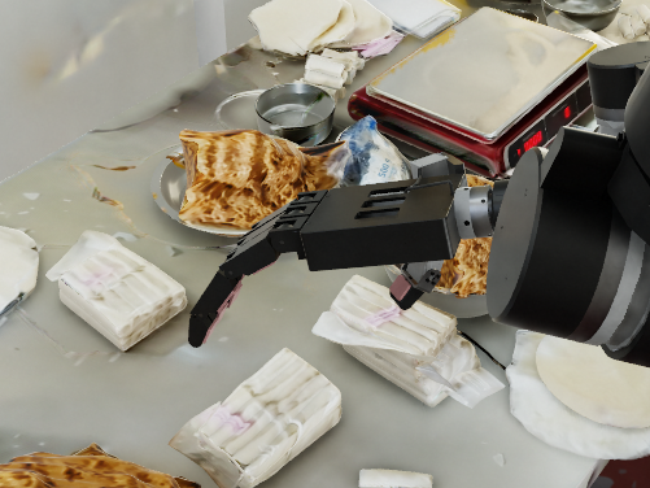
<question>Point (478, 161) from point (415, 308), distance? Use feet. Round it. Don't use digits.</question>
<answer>One foot</answer>
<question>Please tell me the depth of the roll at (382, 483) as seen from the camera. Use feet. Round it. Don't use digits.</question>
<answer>Four feet</answer>
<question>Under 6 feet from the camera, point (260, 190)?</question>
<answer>Yes</answer>
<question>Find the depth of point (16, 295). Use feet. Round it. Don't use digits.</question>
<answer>Four feet</answer>
